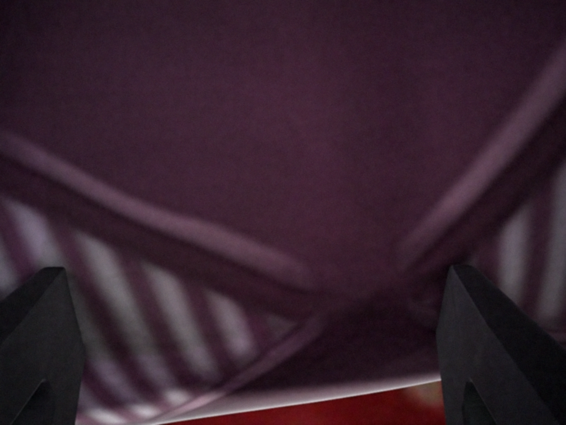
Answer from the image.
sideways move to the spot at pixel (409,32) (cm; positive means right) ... +1.7
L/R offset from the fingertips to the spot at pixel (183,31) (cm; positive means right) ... -0.8
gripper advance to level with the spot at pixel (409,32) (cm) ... 0.7
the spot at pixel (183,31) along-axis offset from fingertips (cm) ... 0.7
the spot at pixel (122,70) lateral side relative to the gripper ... left
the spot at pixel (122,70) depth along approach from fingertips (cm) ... 0.5
